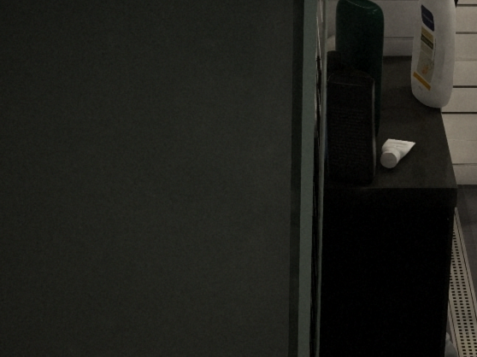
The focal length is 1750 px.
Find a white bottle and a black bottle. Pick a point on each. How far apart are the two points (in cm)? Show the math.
White bottle: at (438, 10), depth: about 278.8 cm
Black bottle: at (342, 106), depth: about 259.3 cm
Difference across the image: about 22.1 cm
Depth difference = 278.8 - 259.3 = 19.5 cm
Distance = sqrt(difference across the image^2 + depth difference^2) = sqrt(22.1^2 + 19.5^2) = 29.5 cm
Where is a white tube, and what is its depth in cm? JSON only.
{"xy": [402, 144], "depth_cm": 274.2}
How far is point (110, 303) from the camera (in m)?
3.29
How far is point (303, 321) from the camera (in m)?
2.73
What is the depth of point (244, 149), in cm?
313.3
